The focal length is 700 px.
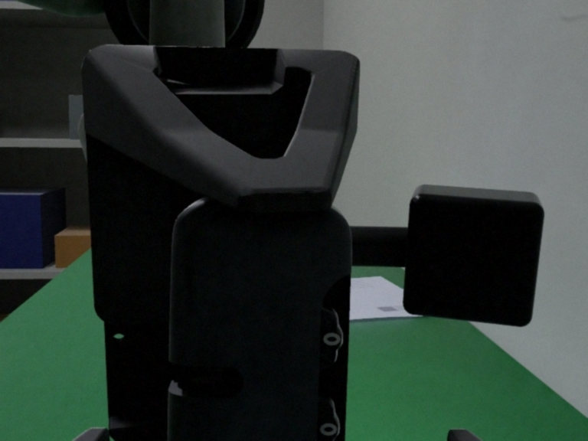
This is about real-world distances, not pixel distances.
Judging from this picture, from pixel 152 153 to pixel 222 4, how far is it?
149mm

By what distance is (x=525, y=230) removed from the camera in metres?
0.219

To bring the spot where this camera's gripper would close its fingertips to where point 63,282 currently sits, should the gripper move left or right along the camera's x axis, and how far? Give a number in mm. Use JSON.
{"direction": "left", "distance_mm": 430}

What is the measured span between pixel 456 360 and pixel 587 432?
0.225 meters

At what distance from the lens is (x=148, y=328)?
211 mm

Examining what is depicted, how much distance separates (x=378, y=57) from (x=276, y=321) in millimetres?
1690

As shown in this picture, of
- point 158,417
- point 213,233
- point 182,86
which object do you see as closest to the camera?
point 213,233

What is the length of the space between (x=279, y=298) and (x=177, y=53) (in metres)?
0.075

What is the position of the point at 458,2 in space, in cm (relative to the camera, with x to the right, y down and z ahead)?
(26.4, -34.9, 112.5)

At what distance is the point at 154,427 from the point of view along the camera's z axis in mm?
211

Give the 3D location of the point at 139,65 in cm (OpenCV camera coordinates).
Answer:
(-3.4, -3.4, 15.6)

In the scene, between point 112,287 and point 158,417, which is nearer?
point 112,287

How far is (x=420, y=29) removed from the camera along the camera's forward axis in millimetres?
1354

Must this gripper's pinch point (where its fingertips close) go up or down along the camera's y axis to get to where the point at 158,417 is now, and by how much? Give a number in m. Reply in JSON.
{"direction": "down", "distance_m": 0.022}

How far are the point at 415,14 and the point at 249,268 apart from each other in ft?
4.469

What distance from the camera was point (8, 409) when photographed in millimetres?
720

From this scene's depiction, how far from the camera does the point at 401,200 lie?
4.940ft

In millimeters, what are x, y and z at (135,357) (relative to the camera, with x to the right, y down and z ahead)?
(-48, 41, 212)

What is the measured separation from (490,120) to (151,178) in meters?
0.876

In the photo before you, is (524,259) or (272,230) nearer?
(272,230)

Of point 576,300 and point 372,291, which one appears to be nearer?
point 576,300

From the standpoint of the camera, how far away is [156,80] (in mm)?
151

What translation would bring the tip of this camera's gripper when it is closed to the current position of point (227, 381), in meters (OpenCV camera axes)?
(-0.010, -0.009, 0.016)

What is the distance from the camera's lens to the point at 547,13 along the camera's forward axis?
2.649 ft

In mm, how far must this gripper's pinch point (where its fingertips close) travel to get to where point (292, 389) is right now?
14

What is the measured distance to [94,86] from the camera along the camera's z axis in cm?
15.7

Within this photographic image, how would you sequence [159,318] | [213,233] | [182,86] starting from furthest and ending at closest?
[159,318] → [182,86] → [213,233]
